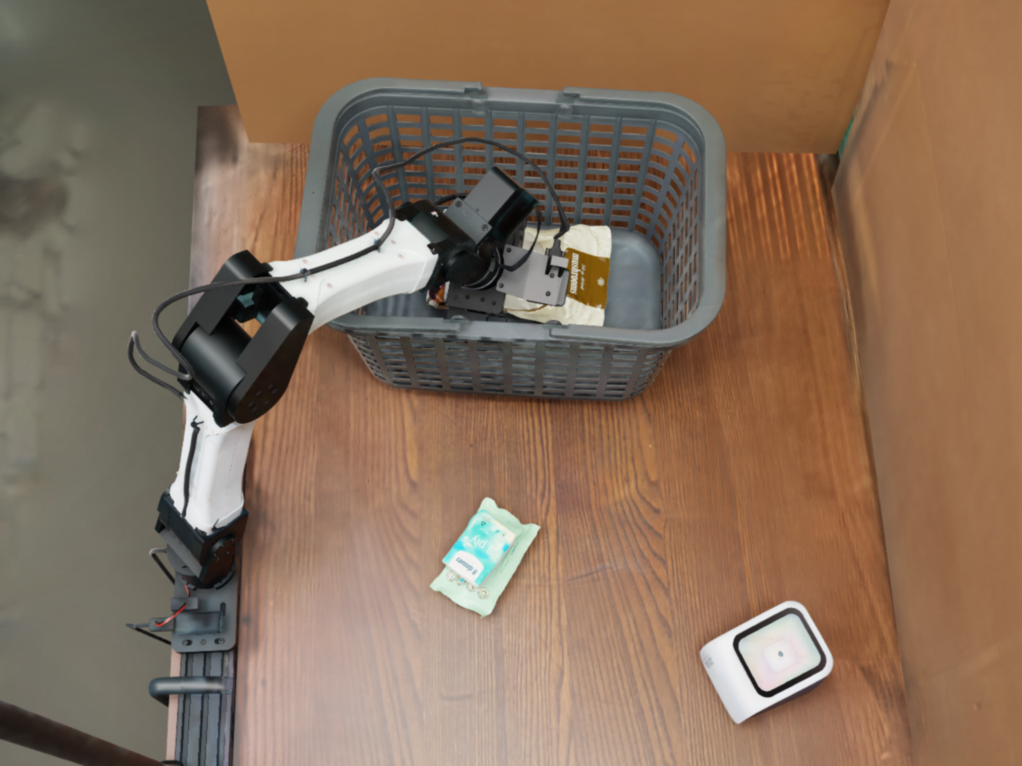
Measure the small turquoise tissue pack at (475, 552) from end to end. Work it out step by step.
True size ≈ 7.5 cm
Endpoints: (459, 575), (499, 522)
Apparent size = √((499 - 459)² + (575 - 522)²) = 66 px
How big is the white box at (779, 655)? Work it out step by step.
True size ≈ 13.4 cm
Endpoints: (716, 690), (820, 634)
Apparent size = √((820 - 716)² + (690 - 634)²) = 118 px
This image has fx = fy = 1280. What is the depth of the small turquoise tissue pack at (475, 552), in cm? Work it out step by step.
Depth = focal length · true size / apparent size = 1280 · 7.5 / 66 = 145.5 cm
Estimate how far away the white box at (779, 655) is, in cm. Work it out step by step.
Depth = focal length · true size / apparent size = 1280 · 13.4 / 118 = 145.4 cm
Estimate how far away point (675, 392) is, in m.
1.554
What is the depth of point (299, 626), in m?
1.442
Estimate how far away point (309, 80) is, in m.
1.565
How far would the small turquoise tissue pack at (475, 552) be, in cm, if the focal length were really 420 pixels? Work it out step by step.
Depth = focal length · true size / apparent size = 420 · 7.5 / 66 = 47.7 cm
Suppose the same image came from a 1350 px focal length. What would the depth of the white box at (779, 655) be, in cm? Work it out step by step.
Depth = focal length · true size / apparent size = 1350 · 13.4 / 118 = 153.3 cm
